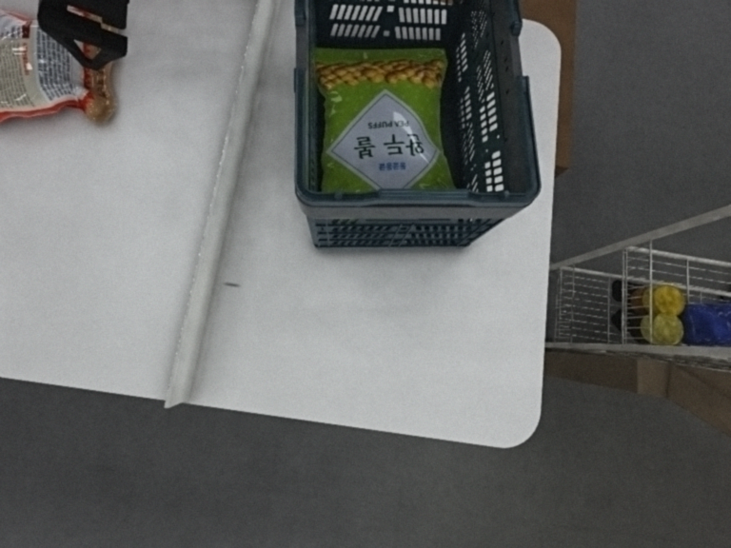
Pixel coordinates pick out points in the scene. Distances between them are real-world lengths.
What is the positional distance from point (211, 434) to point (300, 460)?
279 millimetres

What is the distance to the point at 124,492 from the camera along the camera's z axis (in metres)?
1.025

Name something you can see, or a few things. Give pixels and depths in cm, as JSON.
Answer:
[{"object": "dark teal basket", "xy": [444, 232], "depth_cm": 38.4}, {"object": "white wire rack", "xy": [651, 323], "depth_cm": 76.2}, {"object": "brown carton", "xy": [704, 397], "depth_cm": 67.7}, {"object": "table divider", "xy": [262, 38], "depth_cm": 47.1}]

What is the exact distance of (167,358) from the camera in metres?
0.404

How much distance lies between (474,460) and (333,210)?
110.4 centimetres

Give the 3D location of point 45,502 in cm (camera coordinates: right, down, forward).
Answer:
(-91.0, 65.0, 100.6)

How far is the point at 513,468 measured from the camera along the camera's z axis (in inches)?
44.13

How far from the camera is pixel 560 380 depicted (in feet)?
3.876

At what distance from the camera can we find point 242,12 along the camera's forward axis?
1.604 ft

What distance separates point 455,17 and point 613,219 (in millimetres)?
1172

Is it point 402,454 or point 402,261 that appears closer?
point 402,261

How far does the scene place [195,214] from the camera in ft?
1.428

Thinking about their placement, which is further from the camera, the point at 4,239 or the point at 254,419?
the point at 254,419

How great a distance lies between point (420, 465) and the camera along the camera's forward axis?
3.612ft

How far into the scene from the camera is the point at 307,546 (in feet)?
3.406

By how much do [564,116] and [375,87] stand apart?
91.7 cm

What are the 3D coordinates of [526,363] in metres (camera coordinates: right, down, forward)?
(0.198, 0.111, 0.435)

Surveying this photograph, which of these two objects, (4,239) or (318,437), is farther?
(318,437)
